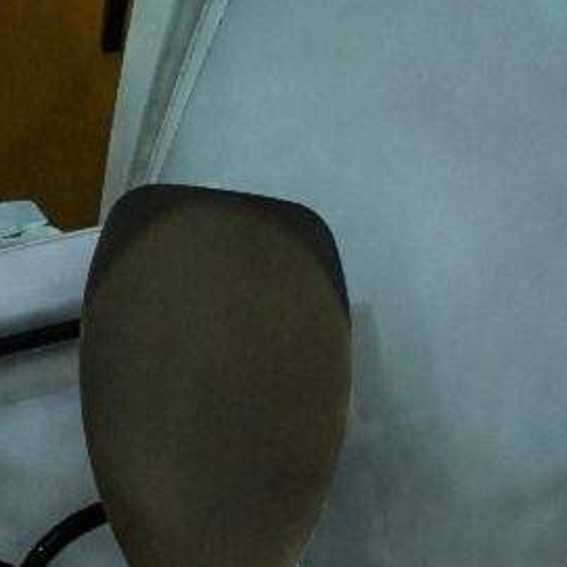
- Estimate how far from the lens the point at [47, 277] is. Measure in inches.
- 5.6 in
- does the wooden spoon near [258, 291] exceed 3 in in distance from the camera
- yes
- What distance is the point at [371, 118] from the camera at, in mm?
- 156 mm
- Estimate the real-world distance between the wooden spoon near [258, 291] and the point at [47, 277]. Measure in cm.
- 7.1 cm
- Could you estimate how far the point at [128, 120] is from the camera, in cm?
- 38.9 cm
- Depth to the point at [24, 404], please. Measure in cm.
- 14.8 cm
